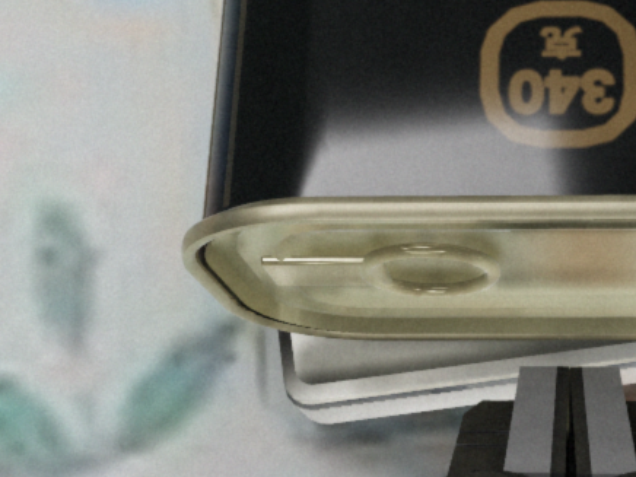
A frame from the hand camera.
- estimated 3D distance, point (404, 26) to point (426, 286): 4.2 cm.
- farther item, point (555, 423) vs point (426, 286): Point (426, 286).
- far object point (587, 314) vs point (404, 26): Point (587, 314).
